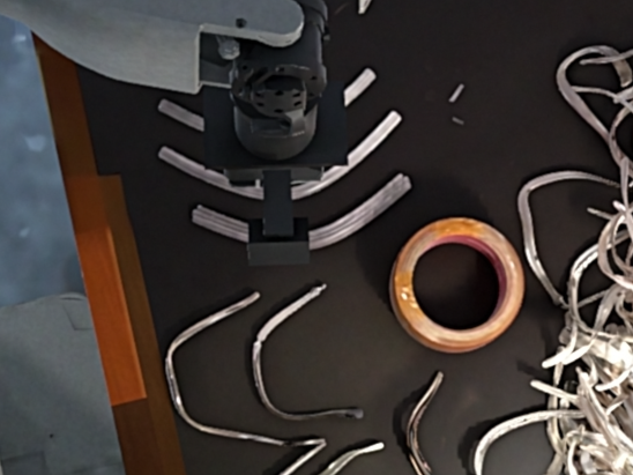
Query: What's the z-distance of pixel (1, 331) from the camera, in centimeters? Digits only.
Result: 183
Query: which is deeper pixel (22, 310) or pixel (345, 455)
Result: pixel (22, 310)
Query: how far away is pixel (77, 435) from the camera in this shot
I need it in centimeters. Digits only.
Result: 181
